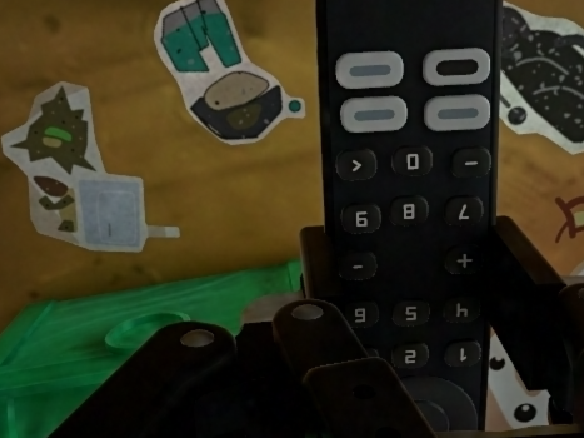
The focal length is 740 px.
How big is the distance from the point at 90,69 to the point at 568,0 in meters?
0.184

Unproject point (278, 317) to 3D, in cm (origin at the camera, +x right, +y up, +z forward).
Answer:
(-0.2, -1.6, 12.2)

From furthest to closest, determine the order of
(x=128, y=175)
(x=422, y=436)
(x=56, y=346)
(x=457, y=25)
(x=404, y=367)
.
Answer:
1. (x=128, y=175)
2. (x=56, y=346)
3. (x=404, y=367)
4. (x=457, y=25)
5. (x=422, y=436)

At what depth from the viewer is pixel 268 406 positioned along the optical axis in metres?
0.120

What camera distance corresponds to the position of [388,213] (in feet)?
0.506

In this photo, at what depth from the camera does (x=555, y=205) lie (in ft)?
1.020

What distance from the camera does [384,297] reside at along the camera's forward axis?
16.1 centimetres

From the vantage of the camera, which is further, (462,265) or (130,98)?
(130,98)

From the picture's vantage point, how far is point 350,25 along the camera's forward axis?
0.141 metres

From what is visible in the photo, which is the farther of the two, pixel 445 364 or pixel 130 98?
pixel 130 98

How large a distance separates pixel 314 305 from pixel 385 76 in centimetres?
4.8

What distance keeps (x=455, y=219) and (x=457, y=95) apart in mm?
26

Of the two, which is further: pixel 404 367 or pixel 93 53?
pixel 93 53

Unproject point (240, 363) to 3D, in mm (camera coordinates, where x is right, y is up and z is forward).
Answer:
(-8, -23, 120)

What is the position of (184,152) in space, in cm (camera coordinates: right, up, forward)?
(-4.3, 2.7, 29.9)

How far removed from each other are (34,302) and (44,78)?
0.099 m

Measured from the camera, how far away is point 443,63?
14.3 cm

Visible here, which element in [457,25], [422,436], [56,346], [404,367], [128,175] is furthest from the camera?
[128,175]

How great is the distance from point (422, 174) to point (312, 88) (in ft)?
0.483

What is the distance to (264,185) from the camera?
305mm

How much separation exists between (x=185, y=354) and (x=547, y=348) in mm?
64

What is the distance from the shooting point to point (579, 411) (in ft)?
0.345

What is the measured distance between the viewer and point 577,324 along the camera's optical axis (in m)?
0.115
